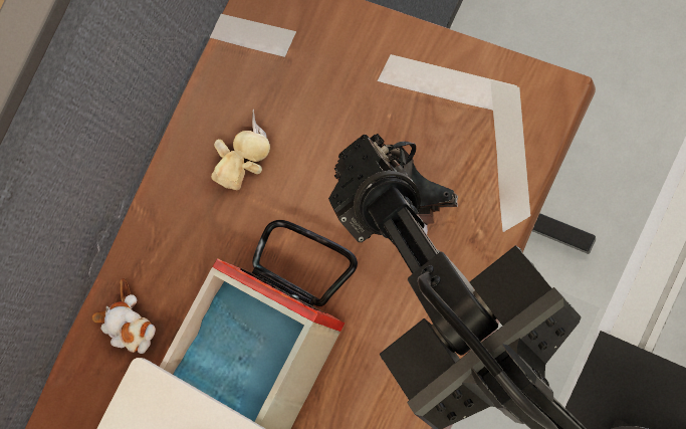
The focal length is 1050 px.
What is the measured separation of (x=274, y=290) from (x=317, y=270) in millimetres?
94

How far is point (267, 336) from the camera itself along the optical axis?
997 millimetres

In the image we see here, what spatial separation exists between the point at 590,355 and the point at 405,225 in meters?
0.297

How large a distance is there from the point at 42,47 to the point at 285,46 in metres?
0.293

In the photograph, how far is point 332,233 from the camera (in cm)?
104.6

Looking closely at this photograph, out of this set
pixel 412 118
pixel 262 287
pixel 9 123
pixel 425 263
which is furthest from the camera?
pixel 412 118

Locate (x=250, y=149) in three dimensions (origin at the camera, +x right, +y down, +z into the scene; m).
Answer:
(-0.094, -0.066, 1.061)

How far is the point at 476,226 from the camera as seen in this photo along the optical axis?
39.68 inches

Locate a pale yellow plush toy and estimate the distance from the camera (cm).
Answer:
[225, 175], 106.6 cm

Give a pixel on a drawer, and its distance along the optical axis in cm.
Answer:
(273, 289), 95.8 cm

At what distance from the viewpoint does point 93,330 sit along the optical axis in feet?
3.600

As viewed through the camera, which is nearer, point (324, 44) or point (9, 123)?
point (9, 123)

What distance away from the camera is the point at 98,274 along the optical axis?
1.109 metres

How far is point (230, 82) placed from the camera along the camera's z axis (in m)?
1.114

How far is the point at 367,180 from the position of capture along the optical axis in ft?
2.500

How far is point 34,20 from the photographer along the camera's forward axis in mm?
885

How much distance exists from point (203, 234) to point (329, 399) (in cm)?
21.8

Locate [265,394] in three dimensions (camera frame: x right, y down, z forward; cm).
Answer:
(-7.2, 16.8, 97.9)

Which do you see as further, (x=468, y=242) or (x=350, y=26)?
(x=350, y=26)
